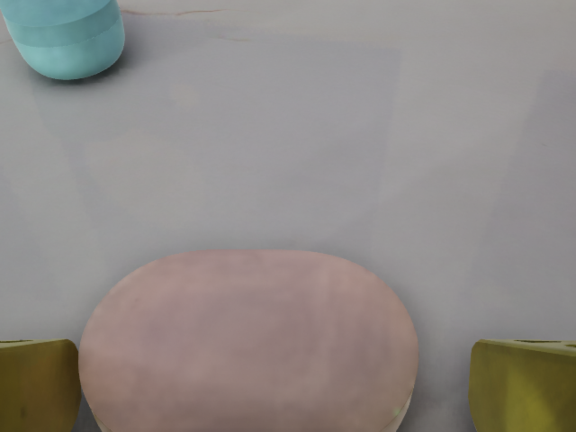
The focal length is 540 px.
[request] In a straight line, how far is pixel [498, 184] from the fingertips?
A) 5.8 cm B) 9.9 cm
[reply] B
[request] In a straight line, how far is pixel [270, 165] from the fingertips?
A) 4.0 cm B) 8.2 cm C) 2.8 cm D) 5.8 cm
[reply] B
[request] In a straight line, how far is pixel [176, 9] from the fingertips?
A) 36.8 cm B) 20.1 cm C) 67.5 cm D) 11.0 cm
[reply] B
